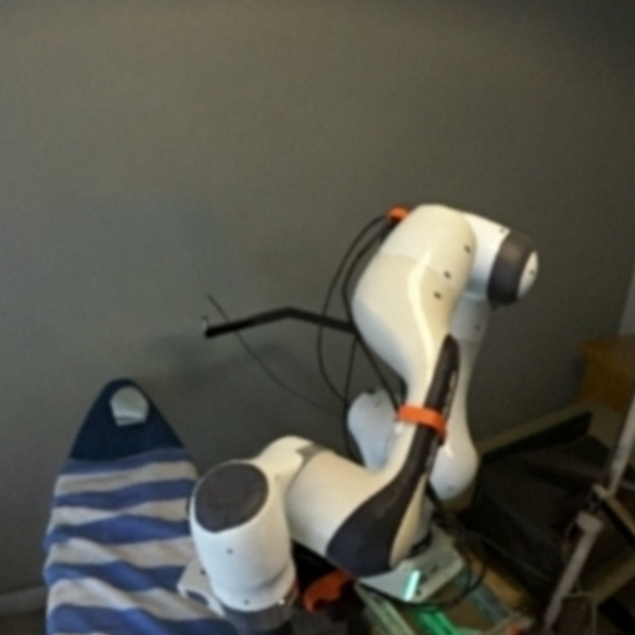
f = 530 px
| the spot at 382,546 vs the spot at 449,237 nearer camera | The spot at 382,546 |
| the spot at 446,7 observed depth | 1.54 metres |
| range to the spot at 561,628 | 0.39 metres |
| the spot at 396,140 distance from lens | 1.66 metres |
